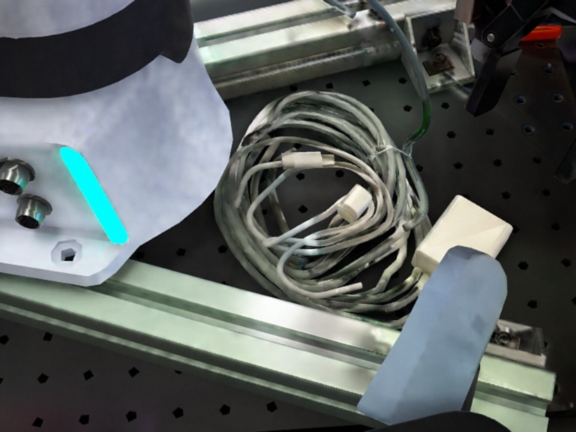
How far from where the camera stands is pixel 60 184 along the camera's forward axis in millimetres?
397

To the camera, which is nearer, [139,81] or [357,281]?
[139,81]

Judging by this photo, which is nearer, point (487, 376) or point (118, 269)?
point (487, 376)

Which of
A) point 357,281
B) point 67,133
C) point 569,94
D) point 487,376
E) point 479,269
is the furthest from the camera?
point 569,94

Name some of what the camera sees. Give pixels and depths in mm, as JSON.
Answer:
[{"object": "coiled grey cable", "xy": [350, 112], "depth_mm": 528}]

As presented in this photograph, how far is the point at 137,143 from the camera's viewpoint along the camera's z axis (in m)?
0.394

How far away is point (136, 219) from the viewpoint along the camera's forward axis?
42.4 cm

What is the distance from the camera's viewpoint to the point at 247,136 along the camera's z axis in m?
0.523

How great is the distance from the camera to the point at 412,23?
0.543m

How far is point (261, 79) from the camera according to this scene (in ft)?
1.802

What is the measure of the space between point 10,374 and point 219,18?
10.28 inches

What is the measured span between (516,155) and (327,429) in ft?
0.710

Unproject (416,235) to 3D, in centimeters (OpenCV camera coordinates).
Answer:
(7.7, 1.2, 48.9)

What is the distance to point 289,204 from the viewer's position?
511mm

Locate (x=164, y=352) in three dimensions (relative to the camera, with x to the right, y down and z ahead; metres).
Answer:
(-0.066, 0.073, 0.442)

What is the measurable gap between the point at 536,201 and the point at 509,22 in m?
0.148

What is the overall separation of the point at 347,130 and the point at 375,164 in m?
0.030

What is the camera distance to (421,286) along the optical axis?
0.466m
